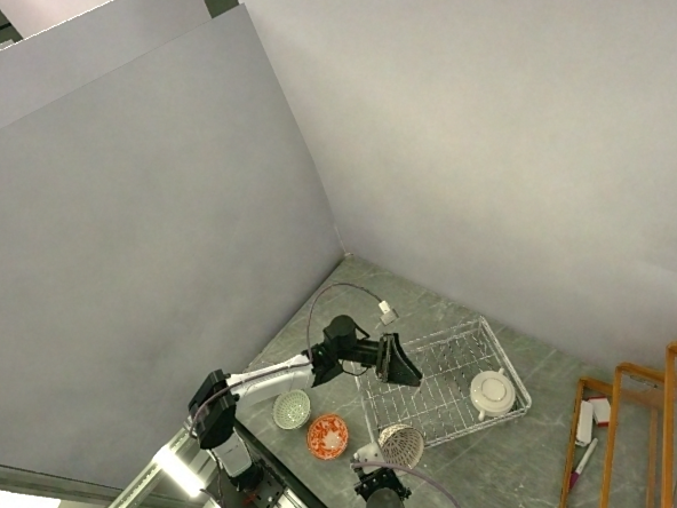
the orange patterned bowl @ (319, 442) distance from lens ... 96.3 cm.
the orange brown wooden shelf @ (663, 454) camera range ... 56.1 cm.
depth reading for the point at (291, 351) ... 119.9 cm.
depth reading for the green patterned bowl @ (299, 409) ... 105.1 cm.
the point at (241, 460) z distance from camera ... 82.0 cm.
